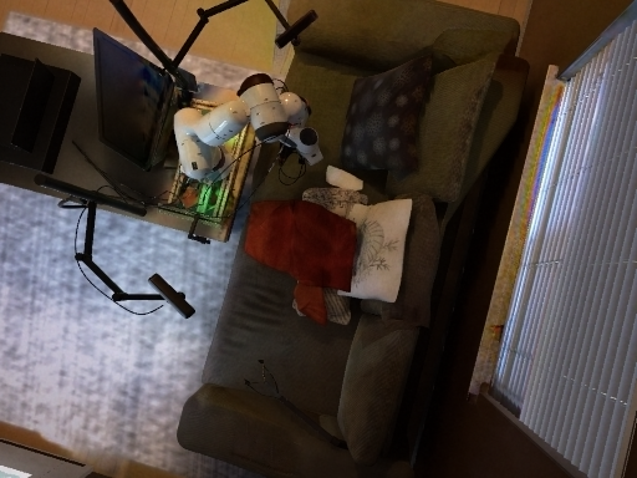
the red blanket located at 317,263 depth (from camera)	2.41 m.
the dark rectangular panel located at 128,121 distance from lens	2.19 m.
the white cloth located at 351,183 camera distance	2.61 m.
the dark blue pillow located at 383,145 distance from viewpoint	2.35 m.
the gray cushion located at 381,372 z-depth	2.09 m.
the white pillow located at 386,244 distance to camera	2.16 m.
